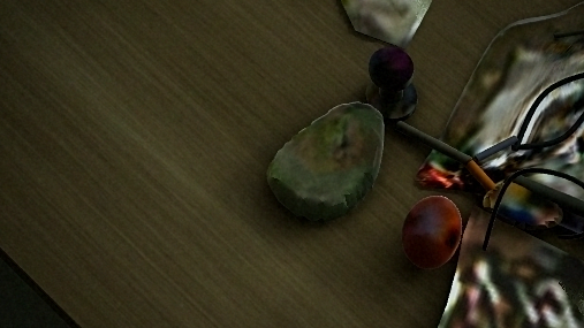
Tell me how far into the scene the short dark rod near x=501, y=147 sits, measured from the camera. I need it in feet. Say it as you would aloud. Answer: Five feet
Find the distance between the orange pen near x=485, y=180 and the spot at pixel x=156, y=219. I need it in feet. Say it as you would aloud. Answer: One foot
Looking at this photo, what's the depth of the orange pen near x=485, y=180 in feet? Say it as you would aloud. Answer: Five feet
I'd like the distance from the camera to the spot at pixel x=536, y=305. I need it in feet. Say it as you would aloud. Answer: Five feet
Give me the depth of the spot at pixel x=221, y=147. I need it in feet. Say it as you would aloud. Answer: Five feet
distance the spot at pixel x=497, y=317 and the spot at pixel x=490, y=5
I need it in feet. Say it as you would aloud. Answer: One foot
